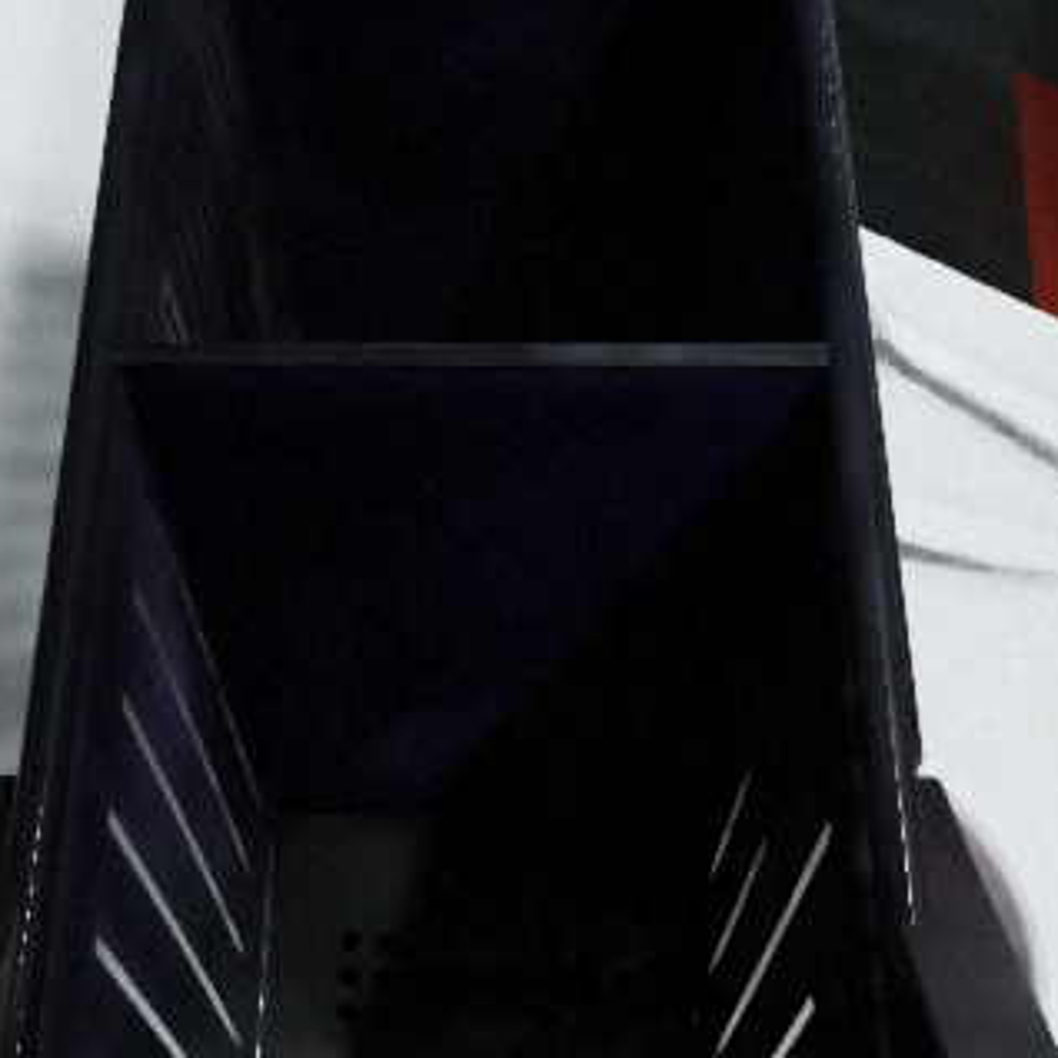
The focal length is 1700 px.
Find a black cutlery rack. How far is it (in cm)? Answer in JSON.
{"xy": [367, 570], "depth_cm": 16.2}
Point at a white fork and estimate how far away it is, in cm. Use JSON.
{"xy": [939, 520], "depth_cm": 39.1}
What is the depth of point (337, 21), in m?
0.194
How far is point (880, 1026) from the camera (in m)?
0.111
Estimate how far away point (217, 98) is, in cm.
17.8
